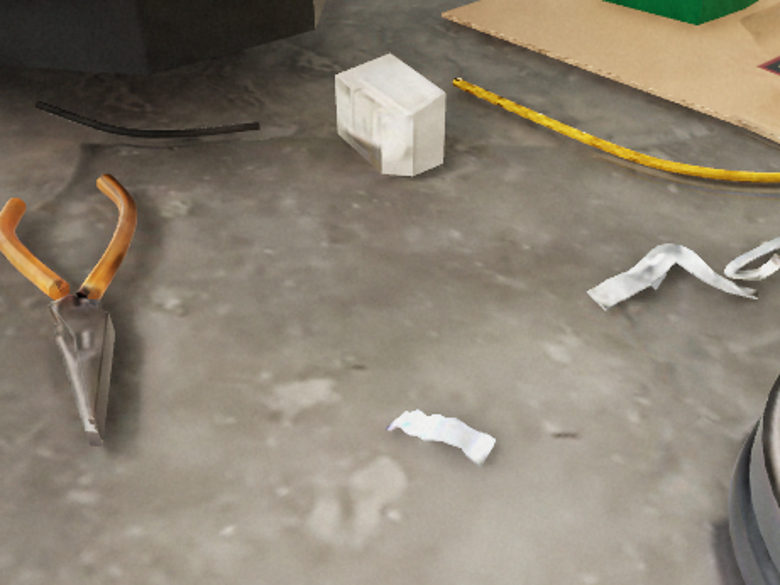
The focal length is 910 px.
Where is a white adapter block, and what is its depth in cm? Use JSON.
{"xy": [395, 97], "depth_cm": 41.9}
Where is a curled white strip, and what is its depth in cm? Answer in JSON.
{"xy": [745, 259], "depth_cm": 40.0}
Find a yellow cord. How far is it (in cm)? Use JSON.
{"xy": [694, 169], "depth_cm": 44.8}
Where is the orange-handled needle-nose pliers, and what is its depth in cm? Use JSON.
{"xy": [78, 332], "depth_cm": 31.3}
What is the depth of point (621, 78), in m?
0.526
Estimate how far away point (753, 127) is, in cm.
49.4
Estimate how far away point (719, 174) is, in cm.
44.8
